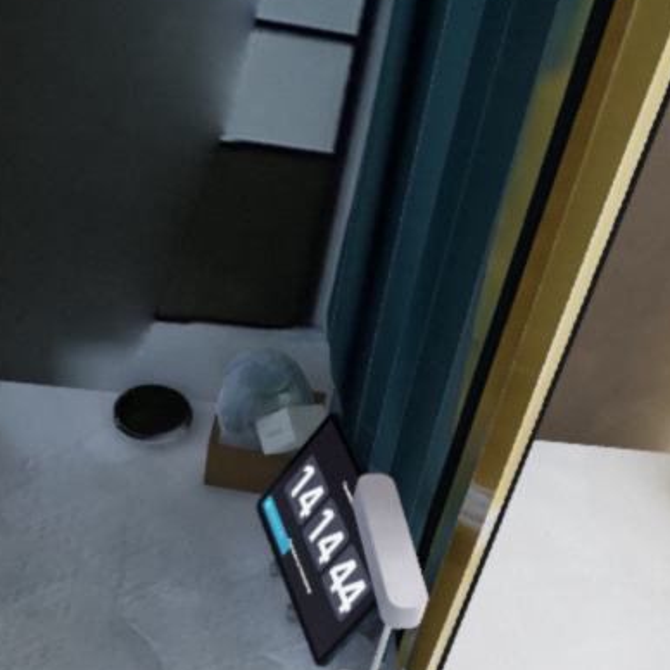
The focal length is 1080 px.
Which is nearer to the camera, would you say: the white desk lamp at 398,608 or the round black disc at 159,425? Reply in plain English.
Pretty sure it's the white desk lamp.

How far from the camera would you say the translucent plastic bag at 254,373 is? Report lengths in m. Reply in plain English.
1.32 m, roughly.

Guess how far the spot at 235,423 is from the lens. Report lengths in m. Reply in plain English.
I'd estimate 1.33 m.

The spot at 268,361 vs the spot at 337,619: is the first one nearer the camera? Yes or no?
No.

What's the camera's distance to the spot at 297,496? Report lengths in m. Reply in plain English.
Somewhere near 1.27 m.

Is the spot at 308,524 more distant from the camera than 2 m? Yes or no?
No.

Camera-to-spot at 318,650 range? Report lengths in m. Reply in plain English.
Somewhere near 1.16 m.

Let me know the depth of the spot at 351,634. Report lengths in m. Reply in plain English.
The camera is 1.13 m from the spot at 351,634.

